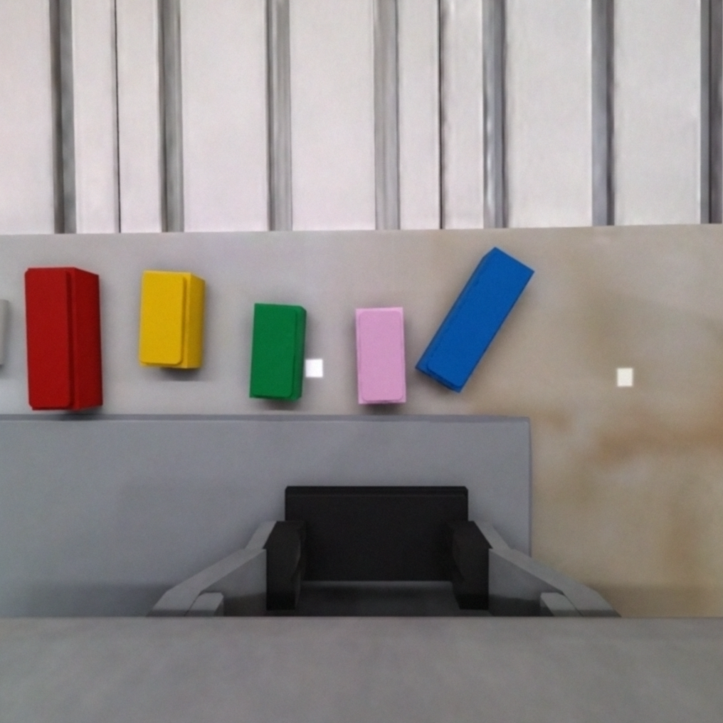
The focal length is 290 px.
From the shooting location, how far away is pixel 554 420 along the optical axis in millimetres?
106

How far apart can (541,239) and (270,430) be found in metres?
0.12

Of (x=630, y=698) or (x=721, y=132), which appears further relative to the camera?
(x=721, y=132)

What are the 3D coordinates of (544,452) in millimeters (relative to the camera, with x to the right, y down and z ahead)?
(68, 34, 106)

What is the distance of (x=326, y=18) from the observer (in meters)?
0.10

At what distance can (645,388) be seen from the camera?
105 mm

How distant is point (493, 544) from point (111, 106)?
19.8 cm

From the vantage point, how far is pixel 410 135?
106 millimetres

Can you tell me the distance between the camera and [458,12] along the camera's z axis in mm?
105

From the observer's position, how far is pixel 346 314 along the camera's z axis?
0.347ft

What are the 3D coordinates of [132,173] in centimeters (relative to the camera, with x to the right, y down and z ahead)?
(-8.5, -6.9, 10.6)

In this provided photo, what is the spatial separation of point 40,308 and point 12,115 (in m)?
0.08

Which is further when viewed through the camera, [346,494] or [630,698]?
[346,494]

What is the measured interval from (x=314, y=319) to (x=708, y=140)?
17.1 cm

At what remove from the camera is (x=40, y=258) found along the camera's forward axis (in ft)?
0.35

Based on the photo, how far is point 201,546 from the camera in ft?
0.34
